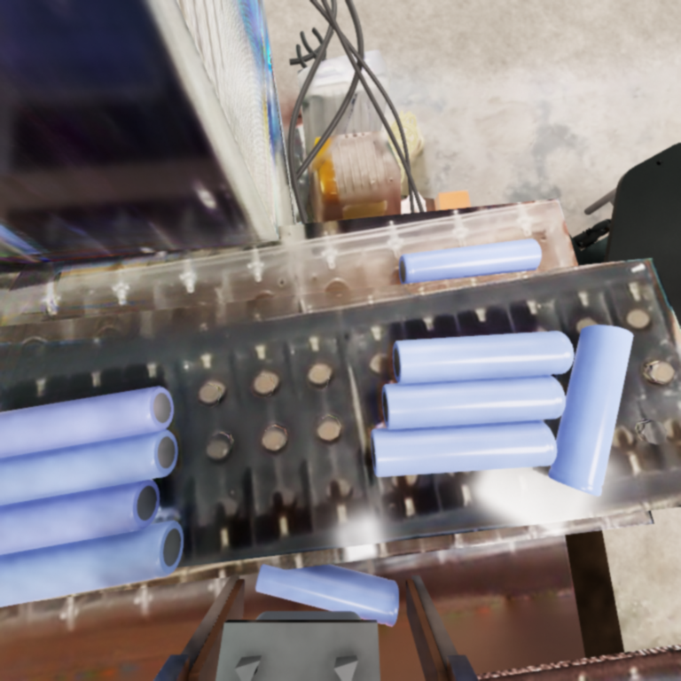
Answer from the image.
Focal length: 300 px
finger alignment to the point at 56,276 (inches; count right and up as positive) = [-6, 6]
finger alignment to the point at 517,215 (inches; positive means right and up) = [4, 7]
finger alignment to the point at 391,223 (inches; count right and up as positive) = [1, 7]
